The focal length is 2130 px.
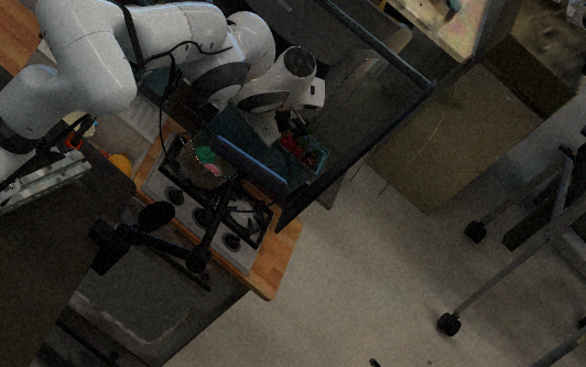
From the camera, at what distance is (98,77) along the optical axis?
142.51 inches

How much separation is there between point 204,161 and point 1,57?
0.49 m

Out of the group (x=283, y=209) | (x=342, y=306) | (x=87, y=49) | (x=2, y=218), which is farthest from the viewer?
(x=342, y=306)

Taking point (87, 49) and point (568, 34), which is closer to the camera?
point (87, 49)

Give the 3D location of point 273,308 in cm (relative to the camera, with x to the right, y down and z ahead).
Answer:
(-5.0, 32.0, 548.4)

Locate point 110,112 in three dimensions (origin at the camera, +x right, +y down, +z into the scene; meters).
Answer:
(-0.312, -0.121, 3.649)

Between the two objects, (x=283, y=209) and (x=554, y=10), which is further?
(x=554, y=10)

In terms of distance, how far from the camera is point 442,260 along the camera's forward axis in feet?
20.09

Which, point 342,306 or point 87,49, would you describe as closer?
point 87,49

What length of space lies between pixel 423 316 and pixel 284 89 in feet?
5.66

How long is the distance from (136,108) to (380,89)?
141.4cm

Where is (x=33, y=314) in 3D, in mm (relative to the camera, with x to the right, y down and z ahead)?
(-466, 235, 3828)

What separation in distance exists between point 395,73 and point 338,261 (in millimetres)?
543

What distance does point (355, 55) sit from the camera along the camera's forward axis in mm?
5243

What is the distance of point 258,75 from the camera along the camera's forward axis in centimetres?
409.0

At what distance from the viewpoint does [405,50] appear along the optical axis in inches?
228.62

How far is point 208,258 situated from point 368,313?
1843 millimetres

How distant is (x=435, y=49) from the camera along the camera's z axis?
18.982 ft

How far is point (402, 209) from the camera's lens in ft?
20.15

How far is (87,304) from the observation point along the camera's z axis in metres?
4.65

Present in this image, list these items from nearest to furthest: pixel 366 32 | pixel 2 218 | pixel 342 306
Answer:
pixel 2 218, pixel 366 32, pixel 342 306

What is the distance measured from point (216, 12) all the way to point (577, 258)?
2.16 metres

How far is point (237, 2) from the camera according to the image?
209.56 inches
